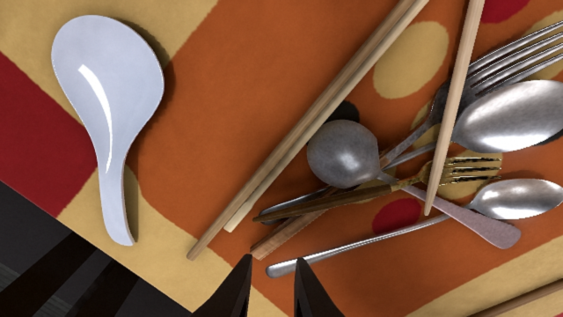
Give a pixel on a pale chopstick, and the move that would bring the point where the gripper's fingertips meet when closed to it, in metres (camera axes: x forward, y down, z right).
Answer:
[471, 31], offset (0.015, -0.107, 0.095)

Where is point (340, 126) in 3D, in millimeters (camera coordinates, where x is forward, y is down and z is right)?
(144, -19, 35)

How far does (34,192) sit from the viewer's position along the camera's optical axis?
0.171 metres

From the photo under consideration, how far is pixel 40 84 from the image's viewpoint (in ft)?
0.466

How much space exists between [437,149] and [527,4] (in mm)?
81

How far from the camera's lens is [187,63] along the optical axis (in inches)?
5.38

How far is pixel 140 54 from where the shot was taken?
129 mm

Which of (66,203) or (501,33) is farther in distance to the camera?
(66,203)

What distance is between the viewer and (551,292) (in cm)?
19.4

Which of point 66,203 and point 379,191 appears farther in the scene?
point 66,203

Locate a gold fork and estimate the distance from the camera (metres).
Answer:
[426,173], 0.150 metres

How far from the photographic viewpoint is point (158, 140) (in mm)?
154

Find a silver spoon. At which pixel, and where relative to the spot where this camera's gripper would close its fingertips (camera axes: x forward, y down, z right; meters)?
[513, 197], offset (0.055, -0.021, 0.153)

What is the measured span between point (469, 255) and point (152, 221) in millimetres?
239

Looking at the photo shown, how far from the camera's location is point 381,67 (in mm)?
136

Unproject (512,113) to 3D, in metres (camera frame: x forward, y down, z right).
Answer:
(0.136, -0.025, 0.128)

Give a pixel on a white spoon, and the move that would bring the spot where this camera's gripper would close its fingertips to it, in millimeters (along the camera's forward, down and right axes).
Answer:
[108, 66], offset (31, -96, -92)

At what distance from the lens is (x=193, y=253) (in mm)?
182

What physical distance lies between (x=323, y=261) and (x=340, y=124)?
0.363 ft

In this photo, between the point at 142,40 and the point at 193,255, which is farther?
the point at 193,255

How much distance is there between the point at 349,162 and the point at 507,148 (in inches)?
3.68
